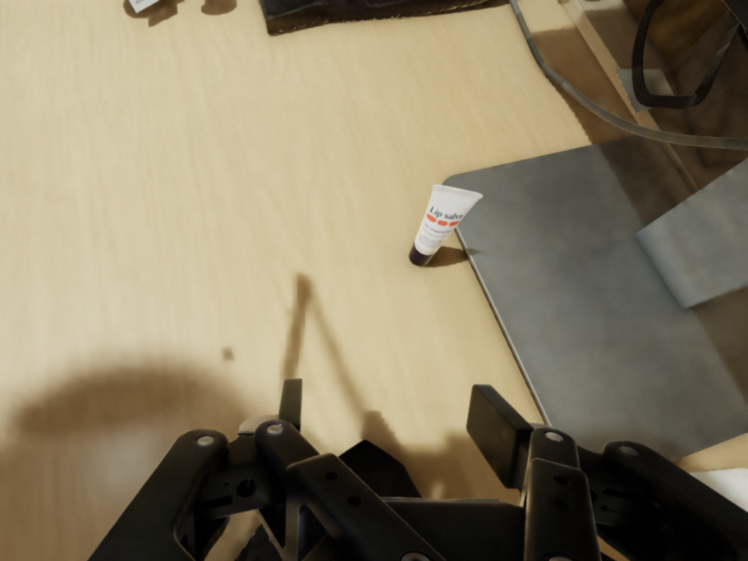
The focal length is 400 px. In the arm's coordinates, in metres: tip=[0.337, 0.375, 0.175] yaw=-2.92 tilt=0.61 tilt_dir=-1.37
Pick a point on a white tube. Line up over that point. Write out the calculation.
White tube: at (449, 213)
Spot straight below the gripper: (352, 420)
Offset right in the image: about 0.052 m
Offset up in the image: about 0.120 m
Image right, in the arm's axes = (cos(yaw), sin(yaw)) = (cos(-2.92), sin(-2.92)) = (-0.976, -0.220)
Image up, in the arm's axes = (-sin(yaw), cos(yaw)) = (0.220, -0.976)
Move = offset right * image right + offset up * image up = 0.052 * (-0.976, -0.220) + 0.120 * (0.220, -0.976) = (-0.024, -0.129) m
Target = tip + move = (0.337, 0.375) + (-0.024, -0.129) = (0.313, 0.246) m
Distance to move = sqrt((-0.024)^2 + (-0.129)^2) = 0.131 m
Lined up already (within 0.02 m)? 0.131 >= 0.02, so no
